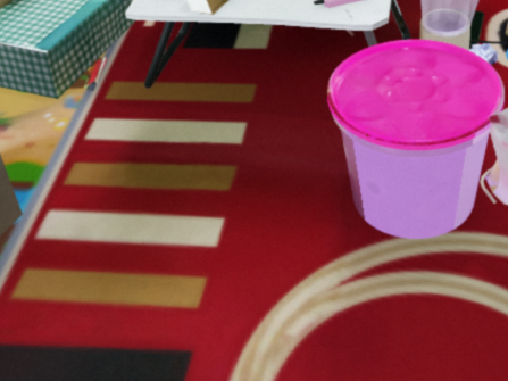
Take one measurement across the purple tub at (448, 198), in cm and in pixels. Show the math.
True size ~ 20.4 cm
Edges: (349, 175), (477, 185)
Size in the image = sqrt((477 - 349)**2 + (185 - 175)**2) = 128 px
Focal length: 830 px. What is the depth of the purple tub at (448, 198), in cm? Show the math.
Depth = focal length * true size / size in the image = 830 * 20.4 / 128 = 132.3 cm
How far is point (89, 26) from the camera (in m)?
1.808
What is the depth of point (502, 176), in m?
1.259
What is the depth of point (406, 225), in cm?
132.9
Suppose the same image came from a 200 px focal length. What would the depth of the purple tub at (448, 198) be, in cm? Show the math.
Depth = focal length * true size / size in the image = 200 * 20.4 / 128 = 31.9 cm
